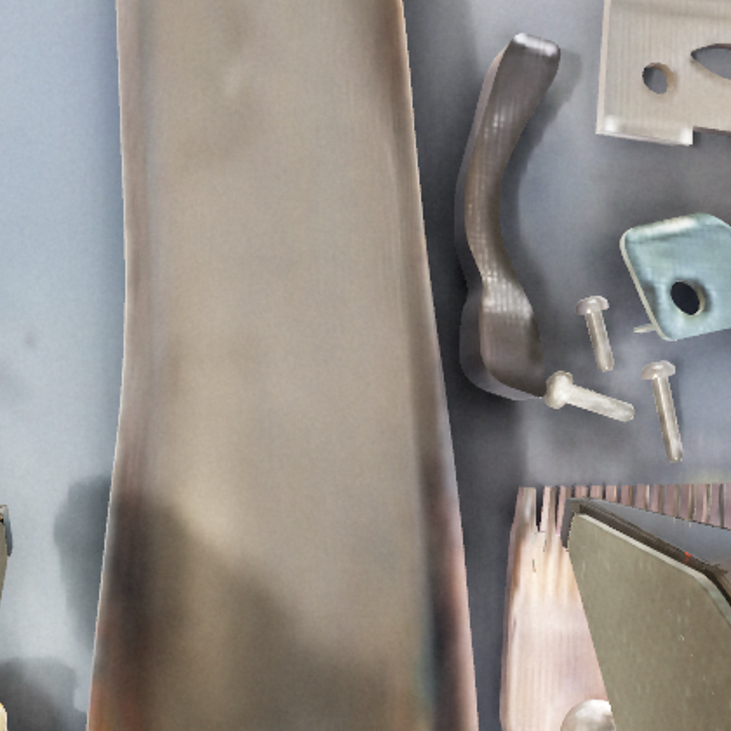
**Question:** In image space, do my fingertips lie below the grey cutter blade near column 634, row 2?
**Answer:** Yes

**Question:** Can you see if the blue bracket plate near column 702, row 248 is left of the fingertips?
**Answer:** No

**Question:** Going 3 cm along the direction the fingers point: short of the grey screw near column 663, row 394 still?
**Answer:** No

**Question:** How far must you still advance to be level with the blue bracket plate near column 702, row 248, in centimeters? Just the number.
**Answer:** 2.5

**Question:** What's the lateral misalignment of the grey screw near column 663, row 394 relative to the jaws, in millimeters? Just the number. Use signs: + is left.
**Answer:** -46

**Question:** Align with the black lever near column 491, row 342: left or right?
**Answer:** right

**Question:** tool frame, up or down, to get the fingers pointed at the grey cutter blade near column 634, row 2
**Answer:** up

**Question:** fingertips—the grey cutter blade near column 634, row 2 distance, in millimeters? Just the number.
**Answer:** 78

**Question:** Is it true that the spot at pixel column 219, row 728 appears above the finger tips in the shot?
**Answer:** No

